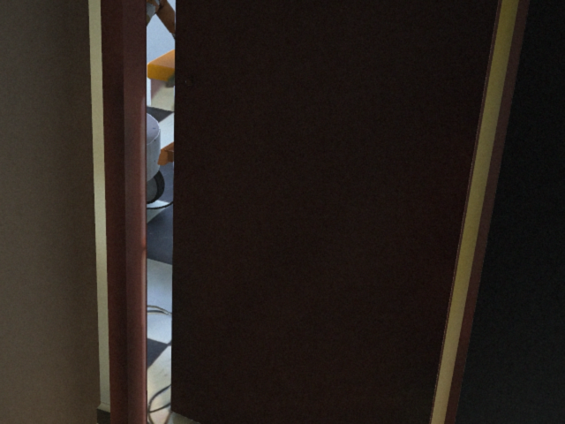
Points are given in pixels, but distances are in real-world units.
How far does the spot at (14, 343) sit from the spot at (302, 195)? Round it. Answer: The segment joining the spot at (302, 195) and the spot at (14, 343) has a length of 0.7 metres.
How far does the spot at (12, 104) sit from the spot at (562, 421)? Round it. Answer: The segment joining the spot at (562, 421) and the spot at (12, 104) has a length of 1.3 metres.
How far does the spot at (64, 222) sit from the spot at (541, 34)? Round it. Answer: The segment joining the spot at (541, 34) and the spot at (64, 222) has a length of 1.1 metres.
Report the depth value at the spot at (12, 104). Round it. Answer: The spot at (12, 104) is at a depth of 1.9 metres.
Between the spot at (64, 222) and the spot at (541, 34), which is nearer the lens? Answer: For the spot at (541, 34) versus the spot at (64, 222), closer to the camera is the spot at (541, 34).
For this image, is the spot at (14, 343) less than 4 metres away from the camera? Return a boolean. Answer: True
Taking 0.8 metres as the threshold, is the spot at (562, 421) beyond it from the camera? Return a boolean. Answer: True
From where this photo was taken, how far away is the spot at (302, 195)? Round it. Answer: Looking through the camera, the spot at (302, 195) is about 2.2 metres away.
